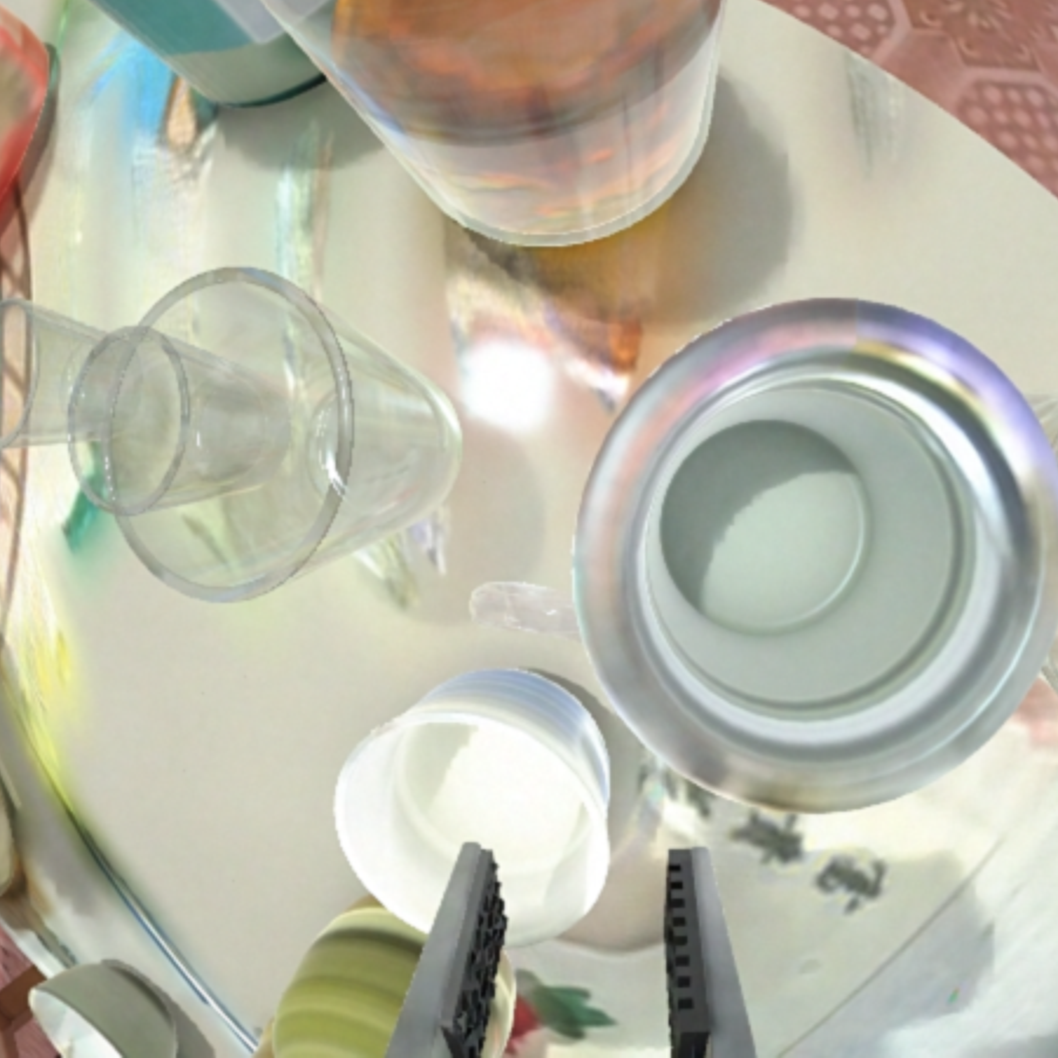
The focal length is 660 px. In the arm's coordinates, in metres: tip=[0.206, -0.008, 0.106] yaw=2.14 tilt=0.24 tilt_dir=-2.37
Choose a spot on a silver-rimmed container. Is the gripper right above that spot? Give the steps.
Silver-rimmed container: pixel (784, 543)
Where the gripper would land: (596, 839)
Error right in the image ≈ 0.042 m
Error up in the image ≈ 0.061 m
Image right, in the arm's axes = (cos(yaw), sin(yaw)) = (cos(2.14), sin(2.14)) = (-0.539, 0.842)
Image up, in the arm's axes = (-sin(yaw), cos(yaw)) = (-0.842, -0.539)
Move = error right * image right + error up * image up = 0.042 * (-0.539, 0.842) + 0.061 * (-0.842, -0.539) = (-0.074, 0.002) m
Goal = tip + move = (0.206, -0.008) + (-0.074, 0.002) = (0.132, -0.006) m
Distance to move = sqrt((-0.074)^2 + 0.002^2) = 0.074 m
Lined up (within 0.02 m)? 0.074 >= 0.02, so no
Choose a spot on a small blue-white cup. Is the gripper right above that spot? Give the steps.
Small blue-white cup: pixel (477, 740)
Where the gripper would land: (596, 839)
Error right in the image ≈ -0.040 m
Error up in the image ≈ 0.001 m
Image right, in the arm's axes = (cos(yaw), sin(yaw)) = (cos(2.14), sin(2.14)) = (-0.539, 0.842)
Image up, in the arm's axes = (-sin(yaw), cos(yaw)) = (-0.842, -0.539)
Move = error right * image right + error up * image up = -0.040 * (-0.539, 0.842) + 0.001 * (-0.842, -0.539) = (0.021, -0.034) m
Goal = tip + move = (0.206, -0.008) + (0.021, -0.034) = (0.227, -0.042) m
Distance to move = sqrt(0.021^2 + (-0.034)^2) = 0.040 m
Lined up (within 0.02 m)? 0.040 >= 0.02, so no
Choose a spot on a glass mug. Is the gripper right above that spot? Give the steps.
Glass mug: pixel (521, 599)
Where the gripper would land: (596, 839)
Error right in the image ≈ -0.011 m
Error up in the image ≈ 0.056 m
Image right, in the arm's axes = (cos(yaw), sin(yaw)) = (cos(2.14), sin(2.14)) = (-0.539, 0.842)
Image up, in the arm's axes = (-sin(yaw), cos(yaw)) = (-0.842, -0.539)
Move = error right * image right + error up * image up = -0.011 * (-0.539, 0.842) + 0.056 * (-0.842, -0.539) = (-0.041, -0.039) m
Goal = tip + move = (0.206, -0.008) + (-0.041, -0.039) = (0.165, -0.047) m
Distance to move = sqrt((-0.041)^2 + (-0.039)^2) = 0.057 m
Lined up (within 0.02 m)? 0.057 >= 0.02, so no
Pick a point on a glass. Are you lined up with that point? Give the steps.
Glass: pixel (200, 411)
Where the gripper would land: (596, 839)
Error right in the image ≈ -0.089 m
Error up in the image ≈ 0.093 m
Image right, in the arm's axes = (cos(yaw), sin(yaw)) = (cos(2.14), sin(2.14)) = (-0.539, 0.842)
Image up, in the arm's axes = (-sin(yaw), cos(yaw)) = (-0.842, -0.539)
Move = error right * image right + error up * image up = -0.089 * (-0.539, 0.842) + 0.093 * (-0.842, -0.539) = (-0.030, -0.125) m
Goal = tip + move = (0.206, -0.008) + (-0.030, -0.125) = (0.176, -0.133) m
Distance to move = sqrt((-0.030)^2 + (-0.125)^2) = 0.129 m
Lined up (within 0.02 m)? 0.129 >= 0.02, so no
